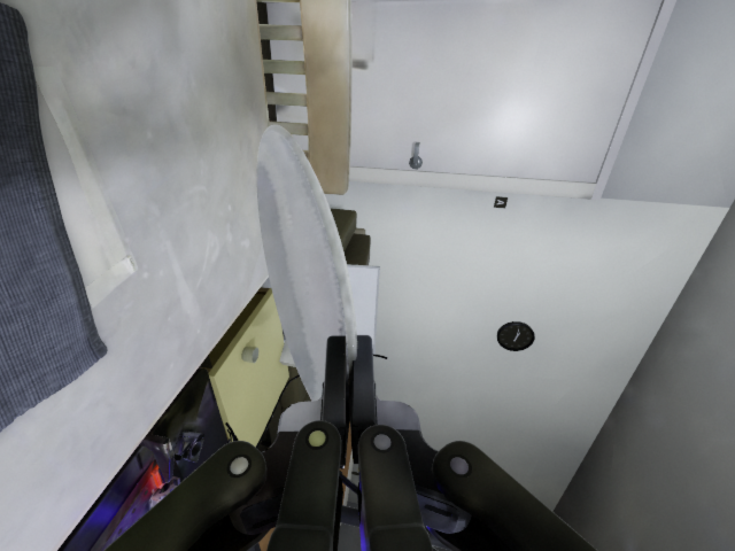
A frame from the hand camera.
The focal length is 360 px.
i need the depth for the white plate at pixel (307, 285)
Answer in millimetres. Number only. 194
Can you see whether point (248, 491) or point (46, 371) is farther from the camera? point (46, 371)
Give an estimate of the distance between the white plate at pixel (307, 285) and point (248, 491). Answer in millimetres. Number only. 122
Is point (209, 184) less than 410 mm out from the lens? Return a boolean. False
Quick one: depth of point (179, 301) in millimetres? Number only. 511
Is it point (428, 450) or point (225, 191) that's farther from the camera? point (225, 191)
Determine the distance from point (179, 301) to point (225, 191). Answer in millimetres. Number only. 202
